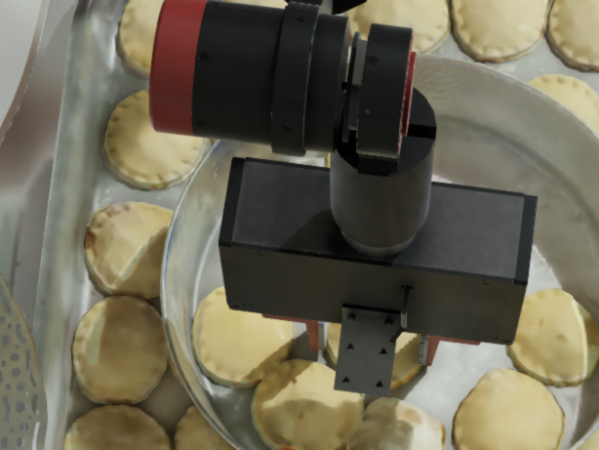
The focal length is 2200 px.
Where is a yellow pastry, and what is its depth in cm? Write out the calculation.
Position in the image: (547, 326)
Endpoints: (542, 382), (573, 298)
Size in the image = √((573 - 542)² + (382 - 298)²) = 90 px
True size ≈ 4.9 cm
Distance = focal length × true size / size in the image = 2200 × 4.9 / 90 = 119.8 cm
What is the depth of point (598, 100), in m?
1.214
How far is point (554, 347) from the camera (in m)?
1.150
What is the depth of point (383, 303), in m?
1.029
